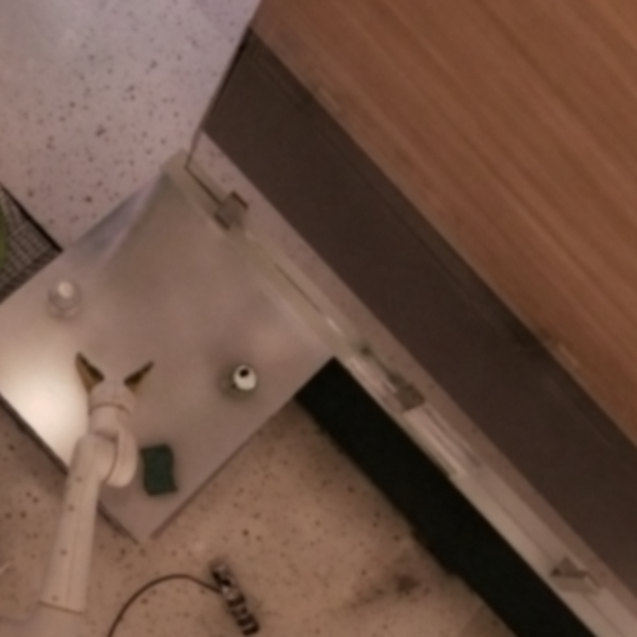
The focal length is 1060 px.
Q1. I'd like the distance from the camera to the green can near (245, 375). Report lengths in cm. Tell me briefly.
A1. Looks like 242 cm.

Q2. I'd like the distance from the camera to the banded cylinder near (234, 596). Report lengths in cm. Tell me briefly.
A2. Looks like 315 cm.

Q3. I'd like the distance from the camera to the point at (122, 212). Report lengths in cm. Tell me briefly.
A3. Looks like 241 cm.

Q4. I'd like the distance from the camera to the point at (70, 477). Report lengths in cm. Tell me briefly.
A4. Looks like 199 cm.

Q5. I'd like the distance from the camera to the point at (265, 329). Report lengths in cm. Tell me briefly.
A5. Looks like 246 cm.

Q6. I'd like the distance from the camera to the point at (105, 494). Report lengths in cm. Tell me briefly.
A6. Looks like 231 cm.

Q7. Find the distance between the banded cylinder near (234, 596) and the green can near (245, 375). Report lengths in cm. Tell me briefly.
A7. 101 cm

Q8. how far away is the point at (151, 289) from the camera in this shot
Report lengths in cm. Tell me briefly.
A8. Estimated at 241 cm.

